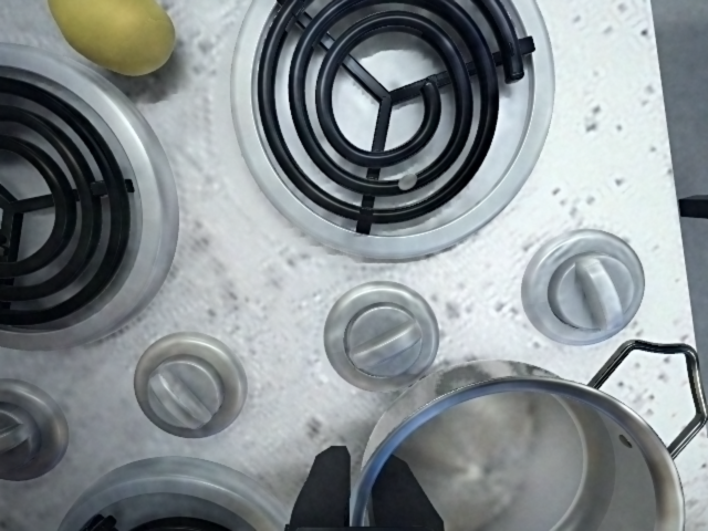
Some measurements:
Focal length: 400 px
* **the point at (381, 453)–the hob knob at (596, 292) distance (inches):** 5
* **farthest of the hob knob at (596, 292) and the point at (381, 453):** hob knob at (596, 292)
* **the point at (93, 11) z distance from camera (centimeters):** 14
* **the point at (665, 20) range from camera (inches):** 28
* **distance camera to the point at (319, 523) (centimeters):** 10
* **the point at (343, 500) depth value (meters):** 0.11
